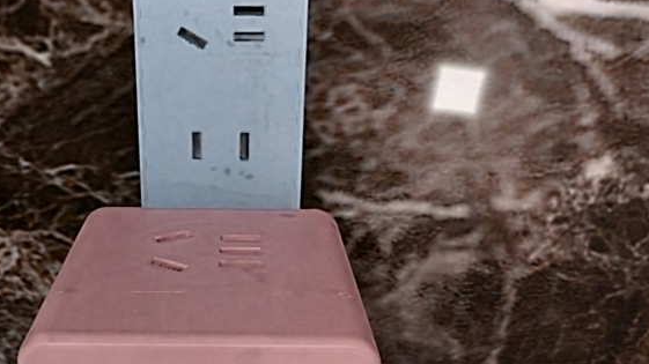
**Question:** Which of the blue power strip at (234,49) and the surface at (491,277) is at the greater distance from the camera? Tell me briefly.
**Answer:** Probably the surface at (491,277).

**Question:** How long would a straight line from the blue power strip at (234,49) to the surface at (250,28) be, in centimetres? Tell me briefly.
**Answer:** I'd say 0.7 centimeters.

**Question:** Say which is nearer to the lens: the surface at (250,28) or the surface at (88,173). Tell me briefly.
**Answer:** It looks like the surface at (250,28) is nearer.

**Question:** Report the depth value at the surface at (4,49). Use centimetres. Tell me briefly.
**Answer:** 20.7 centimeters, roughly.

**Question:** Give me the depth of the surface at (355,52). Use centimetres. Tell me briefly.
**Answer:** I'd estimate 22.0 centimeters.

